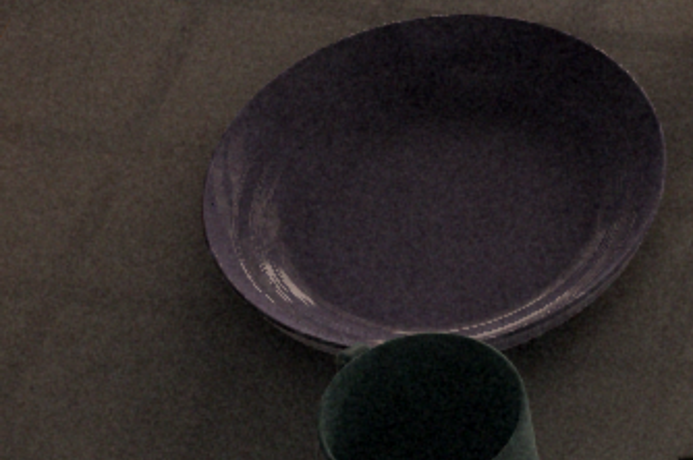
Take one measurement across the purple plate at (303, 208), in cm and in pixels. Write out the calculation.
True span ~ 19.4 cm
Edge pixels: (201, 188), (665, 177)
Span in the image = sqrt((665 - 201)**2 + (188 - 177)**2) = 464 px
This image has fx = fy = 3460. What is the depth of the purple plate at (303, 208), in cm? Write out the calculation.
Distance from the camera = focal length * true span / span in the image = 3460 * 19.4 / 464 = 144.7 cm
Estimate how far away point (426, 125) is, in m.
1.488
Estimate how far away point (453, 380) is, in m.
1.296
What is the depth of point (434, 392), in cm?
130.2
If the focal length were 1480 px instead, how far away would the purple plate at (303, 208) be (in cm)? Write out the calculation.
Distance from the camera = focal length * true span / span in the image = 1480 * 19.4 / 464 = 61.9 cm
